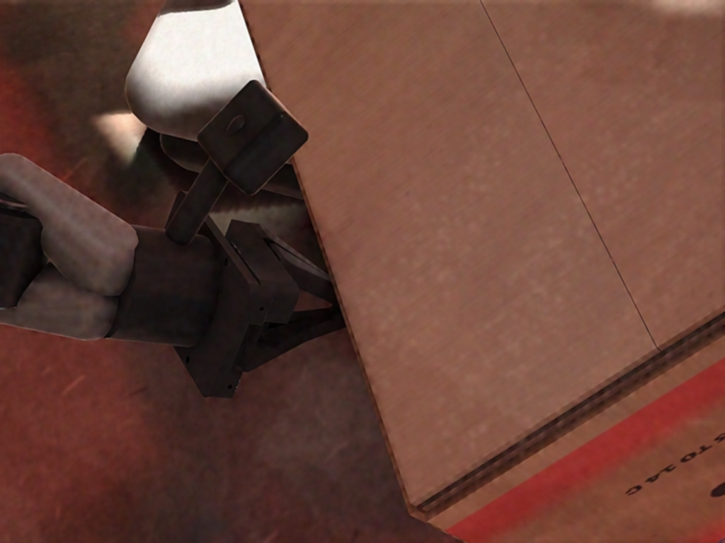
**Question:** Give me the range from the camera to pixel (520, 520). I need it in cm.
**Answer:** 67.8 cm.

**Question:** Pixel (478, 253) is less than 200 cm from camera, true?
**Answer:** Yes.

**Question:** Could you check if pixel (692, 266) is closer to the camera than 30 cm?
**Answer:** No.

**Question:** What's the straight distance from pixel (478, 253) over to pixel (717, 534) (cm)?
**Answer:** 20.3 cm.

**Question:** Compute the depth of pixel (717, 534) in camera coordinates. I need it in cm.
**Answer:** 74.6 cm.

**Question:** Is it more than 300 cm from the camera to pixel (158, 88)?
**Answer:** No.

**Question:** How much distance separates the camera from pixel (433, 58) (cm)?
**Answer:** 76.4 cm.

